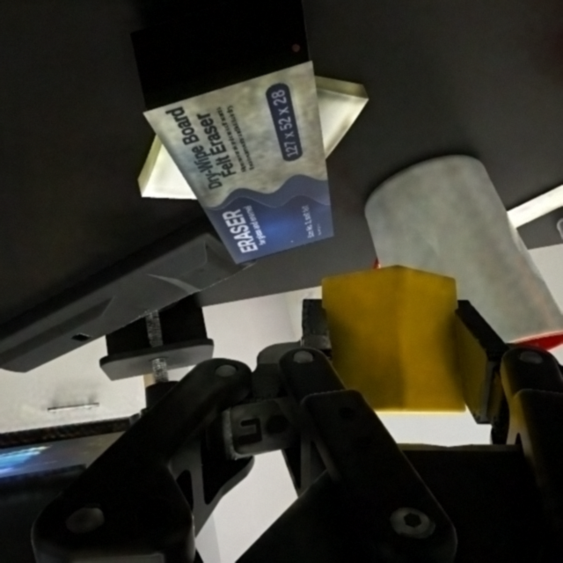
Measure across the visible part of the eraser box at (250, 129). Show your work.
Physical span ≈ 5.2 cm
Endpoints: (162, 144), (320, 118)
Span in the image = sqrt((320 - 162)^2 + (144 - 118)^2) = 160 px
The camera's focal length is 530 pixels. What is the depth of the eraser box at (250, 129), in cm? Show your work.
Distance = focal length * physical span / span in the image = 530 * 5.2 / 160 = 17.2 cm
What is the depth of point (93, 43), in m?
0.174
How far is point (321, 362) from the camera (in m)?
0.124
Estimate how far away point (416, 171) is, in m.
0.291
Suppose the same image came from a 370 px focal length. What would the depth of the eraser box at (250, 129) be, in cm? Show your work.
Distance = focal length * physical span / span in the image = 370 * 5.2 / 160 = 12.0 cm
